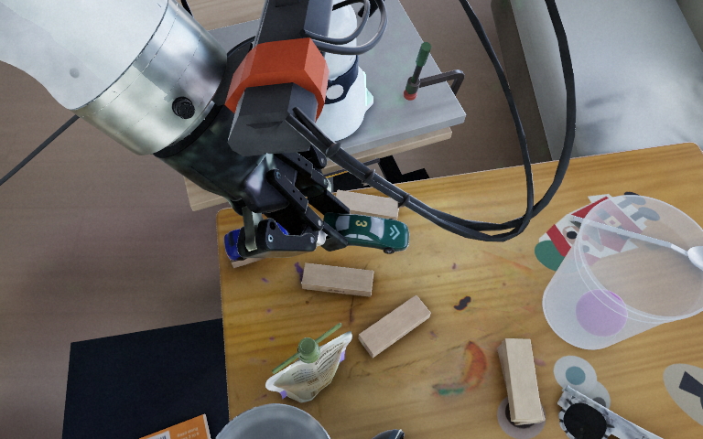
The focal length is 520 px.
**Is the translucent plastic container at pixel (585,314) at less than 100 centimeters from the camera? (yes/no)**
Yes.

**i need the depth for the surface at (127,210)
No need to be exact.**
176 centimeters.

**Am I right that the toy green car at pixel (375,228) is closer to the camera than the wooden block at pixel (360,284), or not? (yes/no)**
Yes.

